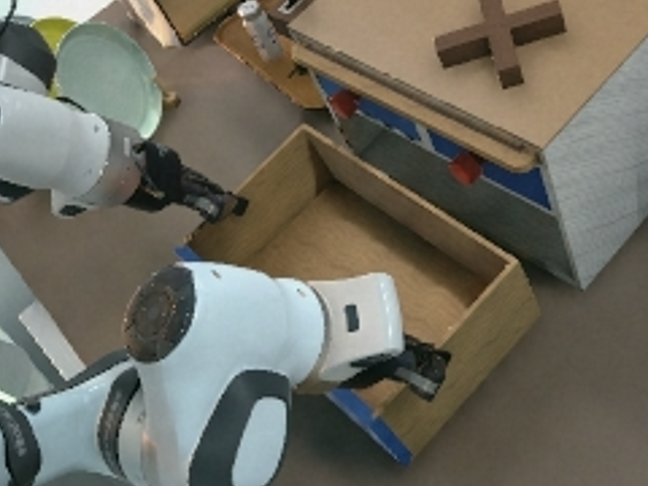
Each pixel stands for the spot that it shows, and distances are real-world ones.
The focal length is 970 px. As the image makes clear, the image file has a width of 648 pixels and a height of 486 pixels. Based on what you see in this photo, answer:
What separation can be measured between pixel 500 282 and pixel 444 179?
10.96 inches

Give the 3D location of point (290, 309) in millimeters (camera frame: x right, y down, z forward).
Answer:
(-25, 49, 725)

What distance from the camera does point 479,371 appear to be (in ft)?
3.27

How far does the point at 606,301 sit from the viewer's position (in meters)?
1.03

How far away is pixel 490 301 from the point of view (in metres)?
0.94

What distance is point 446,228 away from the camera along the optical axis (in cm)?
102.5

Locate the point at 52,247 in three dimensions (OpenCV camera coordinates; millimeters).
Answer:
(-376, 5, 1381)

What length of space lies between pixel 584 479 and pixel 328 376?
32.8 centimetres

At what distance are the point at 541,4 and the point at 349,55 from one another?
0.21m

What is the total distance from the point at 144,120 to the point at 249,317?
0.82 meters

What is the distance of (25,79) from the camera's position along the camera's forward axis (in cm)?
99.1

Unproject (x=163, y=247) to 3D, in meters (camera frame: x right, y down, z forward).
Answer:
(-0.214, 0.005, 1.318)

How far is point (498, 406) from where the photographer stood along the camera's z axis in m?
1.01

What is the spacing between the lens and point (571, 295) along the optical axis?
105.5 cm

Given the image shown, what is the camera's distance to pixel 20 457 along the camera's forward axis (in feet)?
2.25

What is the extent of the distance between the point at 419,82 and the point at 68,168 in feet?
1.16

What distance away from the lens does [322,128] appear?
1.35m
